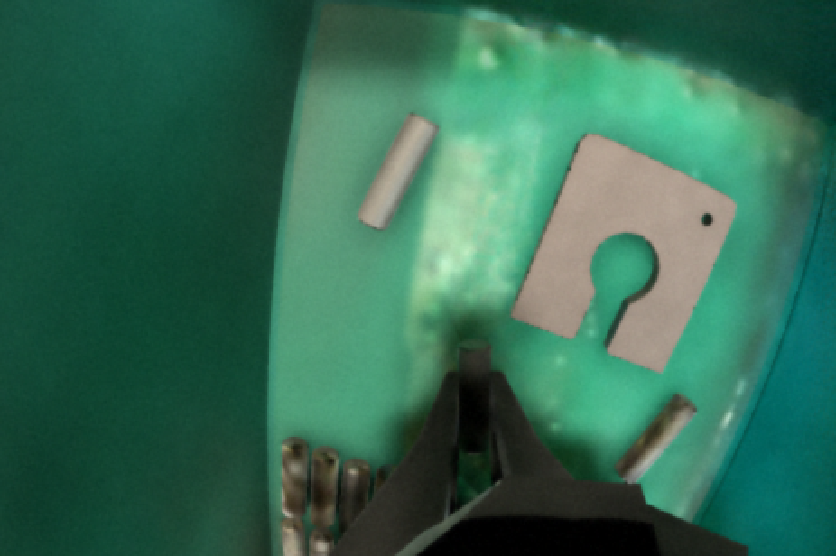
> how much left or right till im lined up with the slotted metal plate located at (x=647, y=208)
(in inches) Return JSON. Positive means right.
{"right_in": 1.8}
> Measured only along the gripper's pointing direction, how far away from the fingertips is the slotted metal plate (inches)? Return JSON.
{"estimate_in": 0.9}
